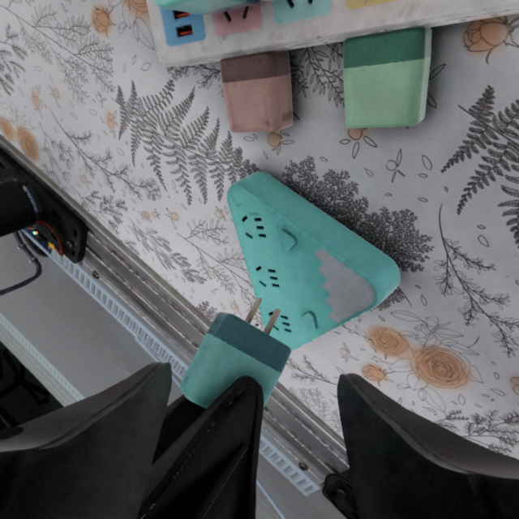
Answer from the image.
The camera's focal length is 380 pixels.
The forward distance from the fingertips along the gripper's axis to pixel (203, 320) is 21 centimetres.
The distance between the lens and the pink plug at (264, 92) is 23 centimetres.
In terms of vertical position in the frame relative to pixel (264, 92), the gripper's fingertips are further down.
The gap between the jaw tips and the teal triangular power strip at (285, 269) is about 15 centimetres.
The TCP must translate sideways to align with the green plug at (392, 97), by 7 centimetres to the right.
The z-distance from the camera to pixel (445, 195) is 23 centimetres.
